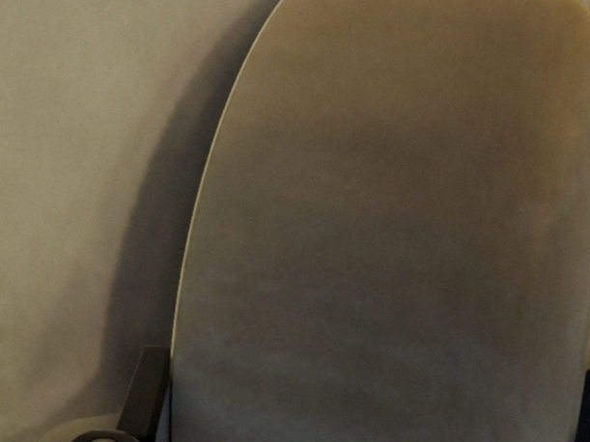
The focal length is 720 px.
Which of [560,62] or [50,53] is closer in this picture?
[50,53]

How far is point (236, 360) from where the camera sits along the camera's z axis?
0.130 metres

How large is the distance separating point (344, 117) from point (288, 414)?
54mm

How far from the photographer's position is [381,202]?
12.7 cm

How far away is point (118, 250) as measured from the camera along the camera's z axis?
0.144 meters

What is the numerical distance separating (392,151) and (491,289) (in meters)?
0.029

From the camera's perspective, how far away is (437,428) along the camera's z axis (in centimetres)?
12.3

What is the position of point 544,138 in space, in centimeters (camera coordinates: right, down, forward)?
(4.3, -1.4, 12.9)

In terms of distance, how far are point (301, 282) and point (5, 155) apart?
54 millimetres

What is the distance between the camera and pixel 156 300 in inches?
6.27

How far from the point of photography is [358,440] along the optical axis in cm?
12.7

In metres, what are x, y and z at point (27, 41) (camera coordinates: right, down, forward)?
(-0.043, -0.029, 0.114)

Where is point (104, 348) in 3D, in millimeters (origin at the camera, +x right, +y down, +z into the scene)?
(-39, 26, 146)

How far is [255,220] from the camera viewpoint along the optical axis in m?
0.131

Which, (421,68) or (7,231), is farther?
(421,68)

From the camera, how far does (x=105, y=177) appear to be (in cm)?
13.7

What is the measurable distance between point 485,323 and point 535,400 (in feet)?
0.052

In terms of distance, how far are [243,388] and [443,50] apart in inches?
2.90

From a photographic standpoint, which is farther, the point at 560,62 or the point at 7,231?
the point at 560,62

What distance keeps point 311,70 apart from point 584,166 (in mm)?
52

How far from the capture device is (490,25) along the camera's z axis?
145mm
